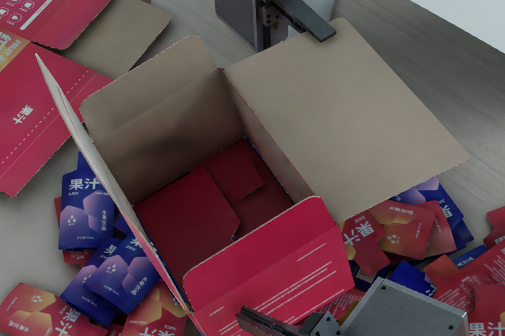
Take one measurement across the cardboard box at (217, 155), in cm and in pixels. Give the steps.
Real size ≈ 31.0 cm
Opposite edges: (123, 215), (377, 54)
Size in the image = √((377 - 123)² + (215 - 54)²) = 301 px
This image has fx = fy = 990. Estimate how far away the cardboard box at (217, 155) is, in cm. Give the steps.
Depth = focal length · real size / size in the image = 990 · 31.0 / 301 = 102.0 cm
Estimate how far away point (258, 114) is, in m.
0.959
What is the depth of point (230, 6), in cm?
111.8
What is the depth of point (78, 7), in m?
1.400
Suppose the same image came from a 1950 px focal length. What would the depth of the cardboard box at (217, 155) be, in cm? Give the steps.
Depth = focal length · real size / size in the image = 1950 · 31.0 / 301 = 200.8 cm
